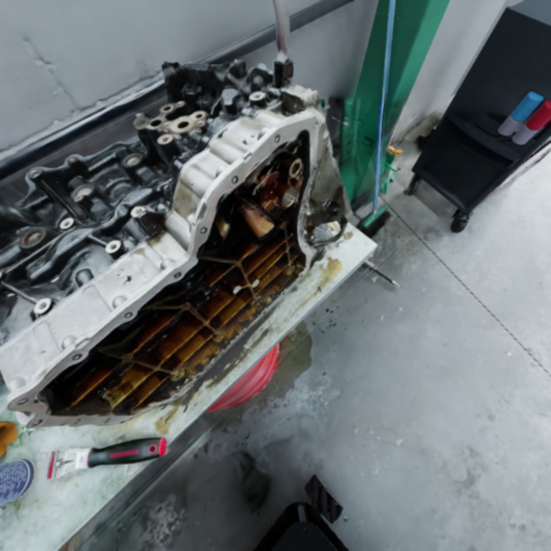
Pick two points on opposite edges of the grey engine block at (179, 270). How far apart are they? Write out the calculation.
Physical span ≈ 40.3 cm
Edges: (76, 154), (239, 337)
Span in pixels = sqrt((239 - 76)^2 + (337 - 154)^2) = 245 px
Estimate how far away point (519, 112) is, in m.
1.041
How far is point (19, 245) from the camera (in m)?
0.338
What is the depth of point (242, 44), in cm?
63.1
